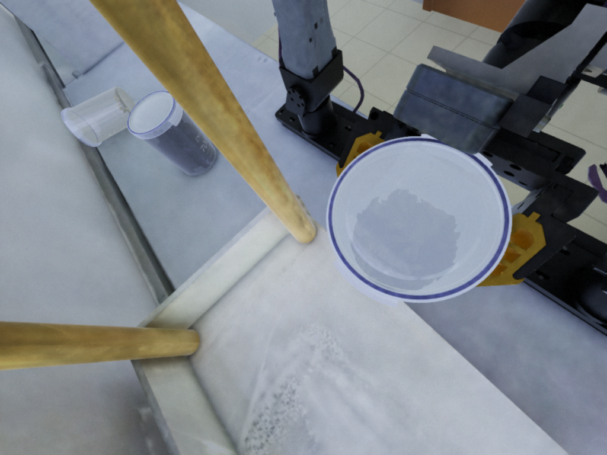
### Can you see whether the clear jar @ (364, 287) or the spot at (101, 183) is farther from the camera?
The spot at (101, 183).

### Can you measure the clear jar @ (364, 287) to the spot at (101, 183)?
Approx. 701 mm.

### Give me the range from the camera to the spot at (231, 170).
Approx. 565 mm.

### So how far away from us is the spot at (591, 258) in this picture?
Approx. 320 mm.

### What margin of depth does the spot at (70, 5) have over the spot at (139, 167)?
Approx. 136 mm.

### Checking: how far is the spot at (209, 110) from my camera right now?
Approx. 142 mm.

### how far apart the spot at (231, 170) and the spot at (139, 167)
Approx. 257 mm.

